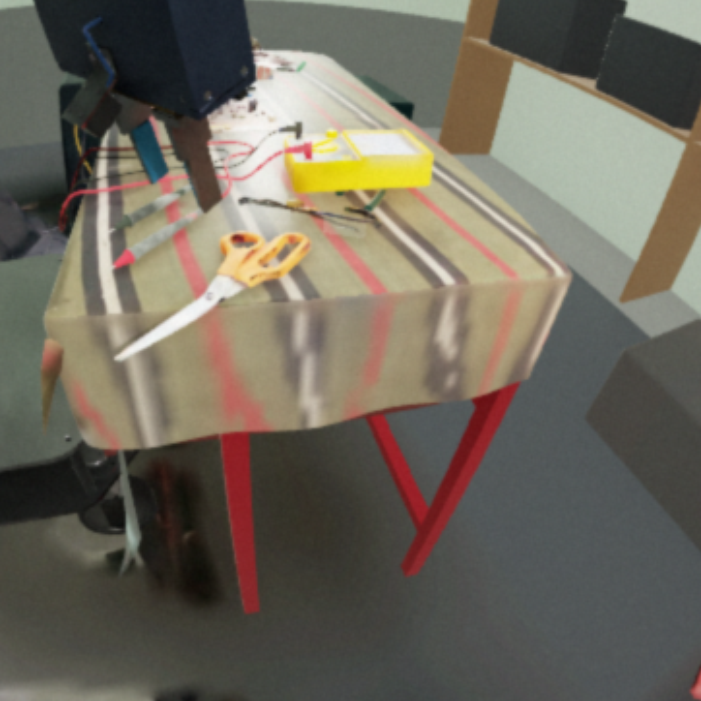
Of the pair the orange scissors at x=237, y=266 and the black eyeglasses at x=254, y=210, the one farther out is the black eyeglasses.
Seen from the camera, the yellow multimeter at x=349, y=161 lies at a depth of 51.0cm.
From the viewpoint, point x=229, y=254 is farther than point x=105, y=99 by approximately 17.9cm.
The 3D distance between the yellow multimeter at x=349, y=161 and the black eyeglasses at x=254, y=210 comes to 11.7cm.
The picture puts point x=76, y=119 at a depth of 23.6cm.
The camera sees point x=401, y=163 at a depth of 52.4cm.
